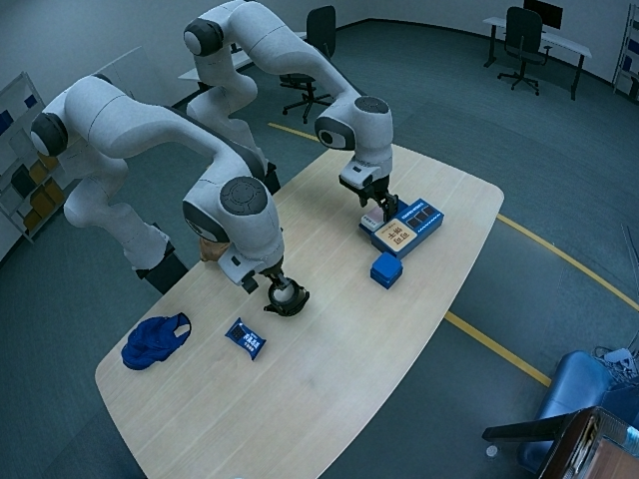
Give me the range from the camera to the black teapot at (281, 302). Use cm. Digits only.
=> 70.6
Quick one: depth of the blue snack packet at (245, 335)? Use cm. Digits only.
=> 69.8
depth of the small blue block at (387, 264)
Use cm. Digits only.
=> 72.0
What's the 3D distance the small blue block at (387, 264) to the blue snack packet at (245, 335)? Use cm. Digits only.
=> 40.4
